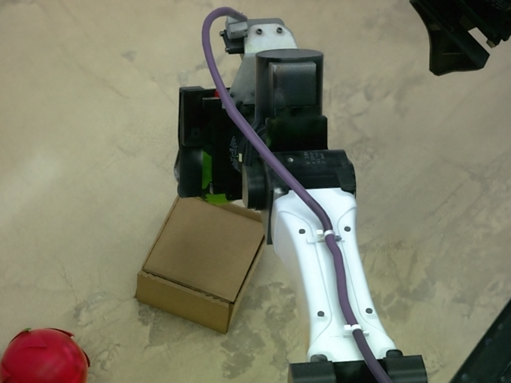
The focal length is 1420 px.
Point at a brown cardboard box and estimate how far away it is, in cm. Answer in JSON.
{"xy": [192, 275], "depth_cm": 144.4}
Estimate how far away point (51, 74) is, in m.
1.646
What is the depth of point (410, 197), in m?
1.592
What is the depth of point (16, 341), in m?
1.378
